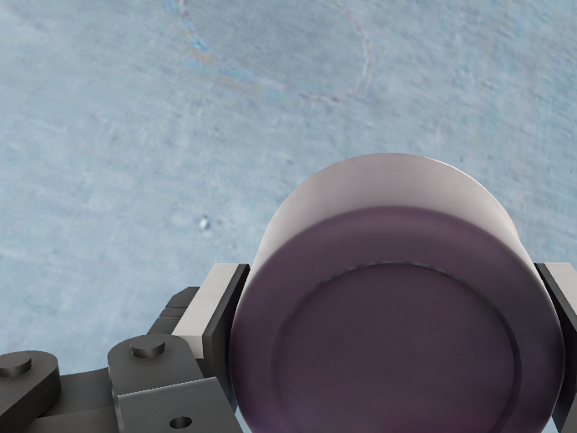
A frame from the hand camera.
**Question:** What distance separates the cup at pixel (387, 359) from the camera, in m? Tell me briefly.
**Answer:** Approximately 0.123 m.

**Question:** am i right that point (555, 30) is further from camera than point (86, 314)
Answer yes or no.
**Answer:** Yes.

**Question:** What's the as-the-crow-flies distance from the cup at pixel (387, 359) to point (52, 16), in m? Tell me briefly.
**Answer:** About 0.246 m.

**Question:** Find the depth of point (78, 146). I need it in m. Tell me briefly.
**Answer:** Maybe 0.292 m.

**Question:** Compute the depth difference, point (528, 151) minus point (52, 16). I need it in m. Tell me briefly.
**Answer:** 0.055 m behind.

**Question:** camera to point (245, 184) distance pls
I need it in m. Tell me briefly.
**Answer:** 0.308 m or so.

